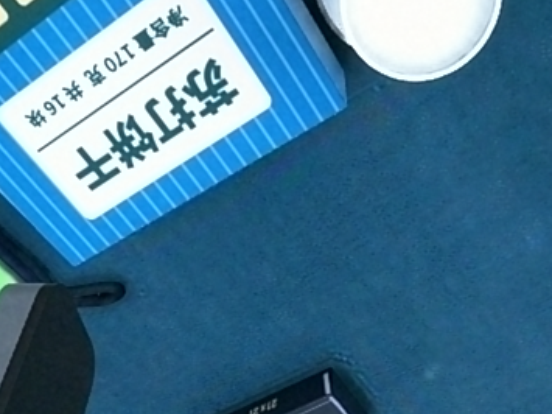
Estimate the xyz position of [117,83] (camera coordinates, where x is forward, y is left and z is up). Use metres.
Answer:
(0.272, 0.066, 0.051)

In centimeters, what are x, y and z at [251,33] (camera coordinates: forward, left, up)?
(25.8, 0.9, 7.0)

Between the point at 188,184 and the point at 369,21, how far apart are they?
0.380 ft

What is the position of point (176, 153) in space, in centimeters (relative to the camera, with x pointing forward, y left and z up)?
(28.4, 4.4, 2.3)

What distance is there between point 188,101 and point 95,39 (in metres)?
0.044

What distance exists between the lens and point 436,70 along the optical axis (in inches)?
8.63

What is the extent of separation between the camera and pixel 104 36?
263mm

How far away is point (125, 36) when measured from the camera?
26.3cm

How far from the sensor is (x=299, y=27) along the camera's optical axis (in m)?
0.256

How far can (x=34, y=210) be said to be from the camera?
30.2cm

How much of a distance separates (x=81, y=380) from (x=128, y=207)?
0.211 metres

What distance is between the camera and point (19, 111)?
0.920 feet

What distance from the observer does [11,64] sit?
10.69 inches

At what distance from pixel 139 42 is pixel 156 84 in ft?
0.059

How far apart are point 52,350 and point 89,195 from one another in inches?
8.76

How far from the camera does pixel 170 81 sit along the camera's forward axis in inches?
10.61

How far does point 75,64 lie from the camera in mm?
270
